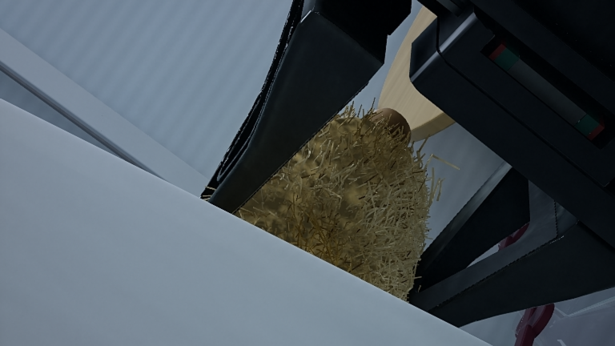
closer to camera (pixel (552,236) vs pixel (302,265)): pixel (302,265)
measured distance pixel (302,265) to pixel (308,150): 12 cm
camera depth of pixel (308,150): 44 cm
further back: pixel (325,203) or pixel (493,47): pixel (325,203)
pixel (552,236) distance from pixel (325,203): 6 cm
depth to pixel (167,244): 30 cm
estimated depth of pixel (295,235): 42 cm
